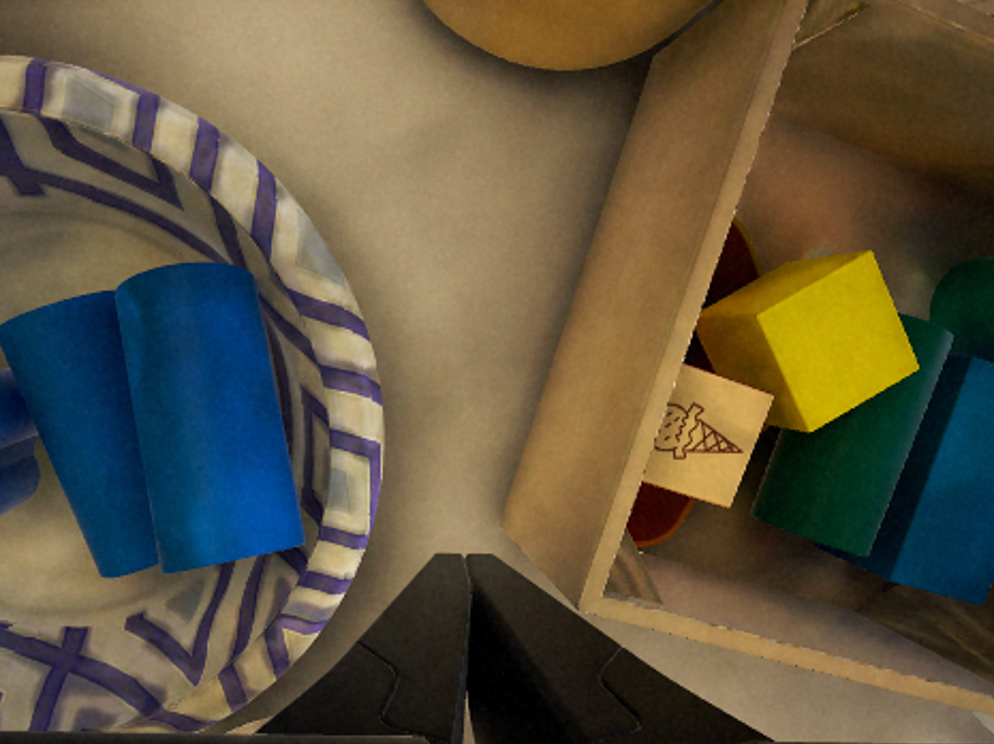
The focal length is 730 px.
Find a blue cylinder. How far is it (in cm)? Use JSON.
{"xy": [204, 462], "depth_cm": 13.9}
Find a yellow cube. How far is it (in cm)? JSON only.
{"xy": [856, 334], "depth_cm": 15.7}
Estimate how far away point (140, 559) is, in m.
0.16
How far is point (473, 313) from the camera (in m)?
0.19
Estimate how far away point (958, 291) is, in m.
0.20
